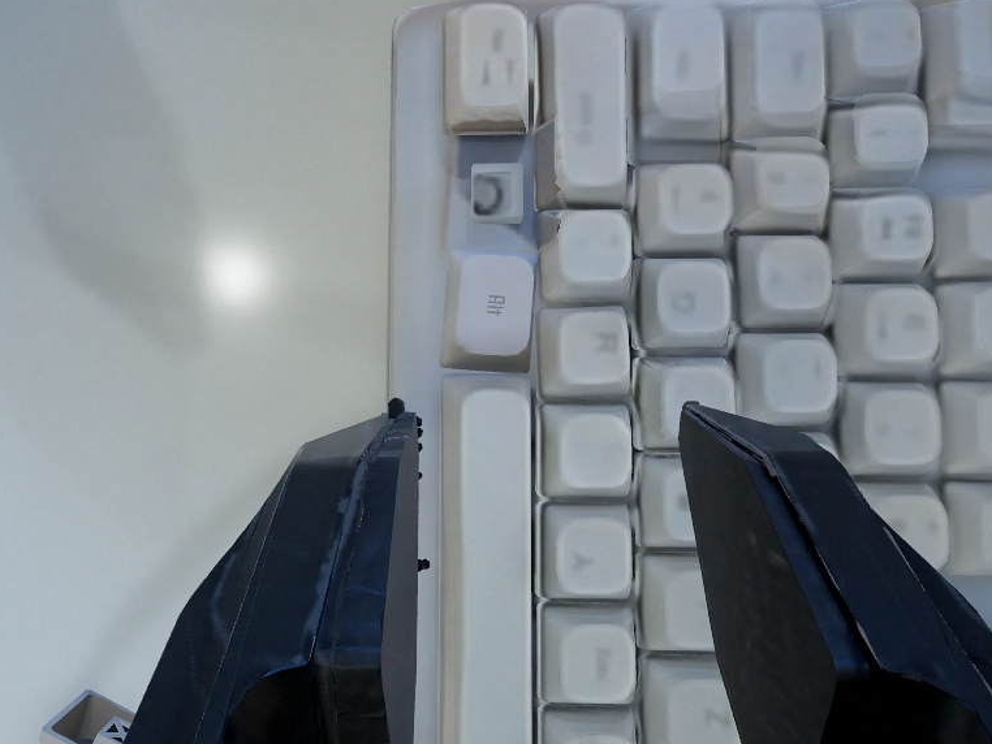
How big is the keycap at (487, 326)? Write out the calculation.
Physical size ≈ 2.2 cm
Edges: (484, 370), (493, 252)
Size in the image = √((493 - 484)² + (370 - 252)²) = 118 px
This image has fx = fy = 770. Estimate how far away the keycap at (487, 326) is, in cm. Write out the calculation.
Depth = focal length × physical size / size in the image = 770 × 2.2 / 118 = 14.4 cm
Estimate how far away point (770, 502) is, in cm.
6.8
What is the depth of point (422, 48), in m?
0.164
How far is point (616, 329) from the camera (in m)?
0.143
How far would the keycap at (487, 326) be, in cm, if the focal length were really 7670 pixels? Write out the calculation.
Depth = focal length × physical size / size in the image = 7670 × 2.2 / 118 = 143.0 cm
